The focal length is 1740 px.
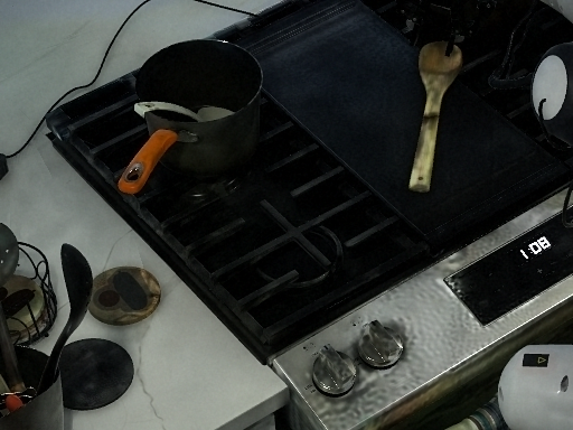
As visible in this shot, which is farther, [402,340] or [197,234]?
[197,234]

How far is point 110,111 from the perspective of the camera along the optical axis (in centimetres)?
244.0

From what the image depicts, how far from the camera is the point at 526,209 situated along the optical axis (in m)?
2.282

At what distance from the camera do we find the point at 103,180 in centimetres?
237.1

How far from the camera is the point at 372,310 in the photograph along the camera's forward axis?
217.7 cm

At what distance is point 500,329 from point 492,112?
1.191 feet

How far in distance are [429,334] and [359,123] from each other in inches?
14.59

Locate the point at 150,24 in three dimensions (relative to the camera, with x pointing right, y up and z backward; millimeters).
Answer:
(-206, 289, -2628)

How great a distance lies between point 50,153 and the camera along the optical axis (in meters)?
2.432

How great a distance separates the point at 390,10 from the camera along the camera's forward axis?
2.576m

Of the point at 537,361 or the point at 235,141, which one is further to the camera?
the point at 235,141

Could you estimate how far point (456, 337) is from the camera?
7.110 feet

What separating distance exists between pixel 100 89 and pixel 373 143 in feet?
1.344

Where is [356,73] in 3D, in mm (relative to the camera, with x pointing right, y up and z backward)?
(100, 202, -2478)

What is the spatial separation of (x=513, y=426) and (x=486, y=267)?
17.44 inches

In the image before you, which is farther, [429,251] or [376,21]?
[376,21]

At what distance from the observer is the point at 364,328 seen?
7.092 ft
